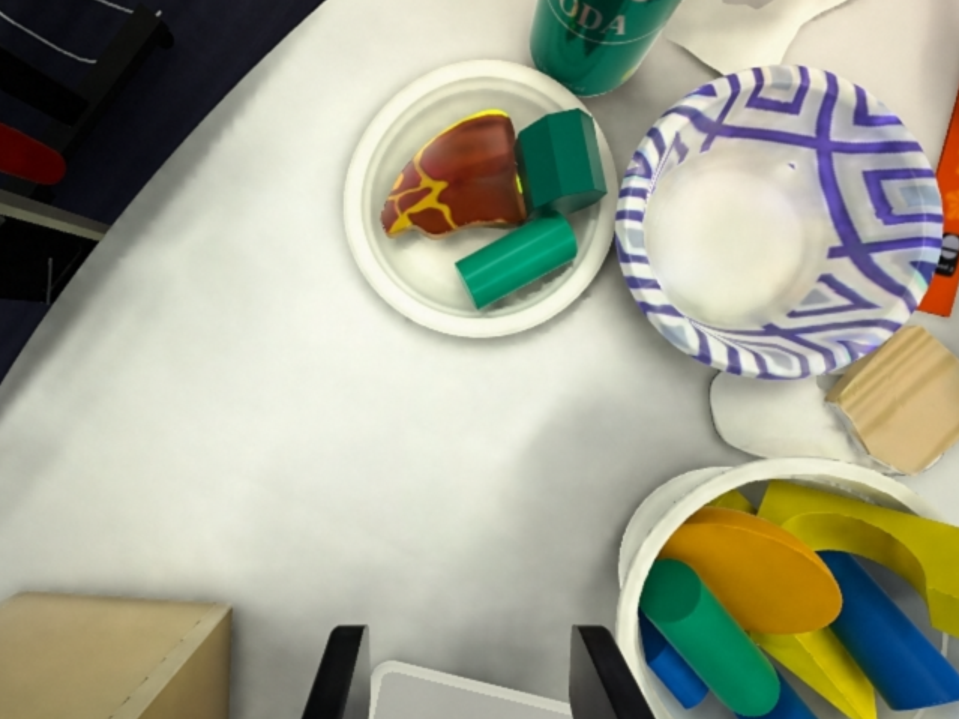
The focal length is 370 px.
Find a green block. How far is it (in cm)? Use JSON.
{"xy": [550, 159], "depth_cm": 17.8}
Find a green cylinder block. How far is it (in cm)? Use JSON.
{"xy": [502, 273], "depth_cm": 18.9}
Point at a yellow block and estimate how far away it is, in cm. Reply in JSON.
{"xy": [940, 548], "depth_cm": 13.9}
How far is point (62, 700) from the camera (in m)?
0.164
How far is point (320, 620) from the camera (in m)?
0.223
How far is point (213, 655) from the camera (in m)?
0.209
